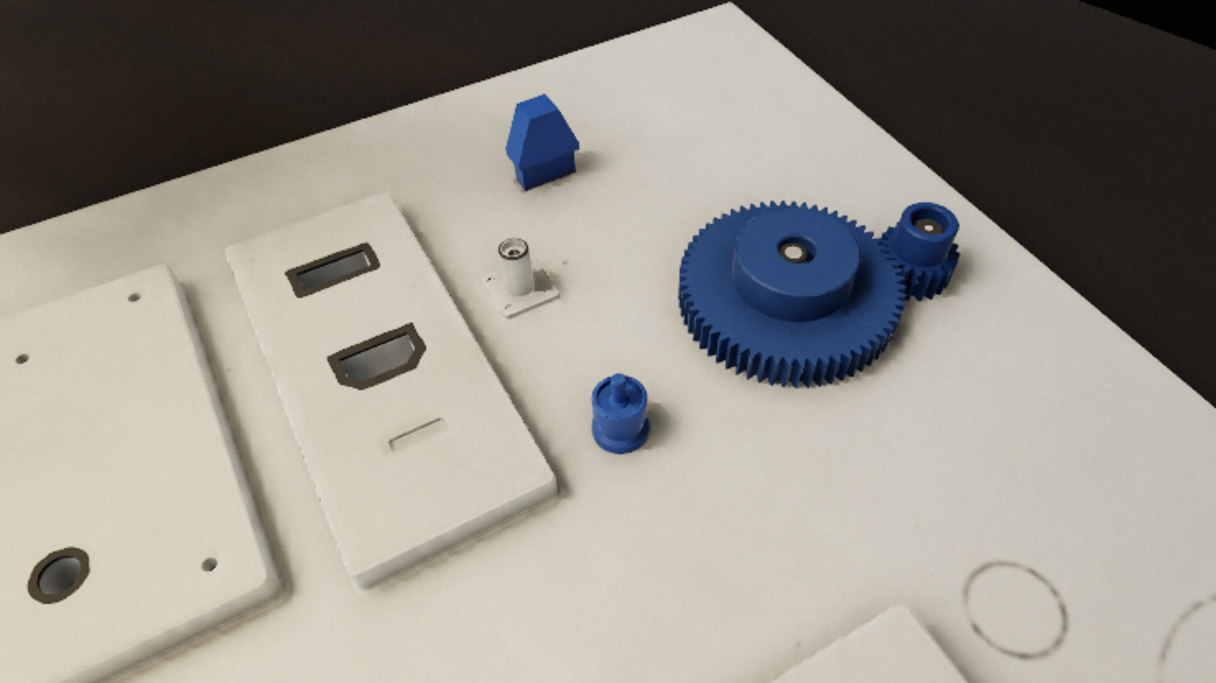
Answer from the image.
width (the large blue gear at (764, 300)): 6.1 centimetres
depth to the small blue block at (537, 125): 23.6 centimetres
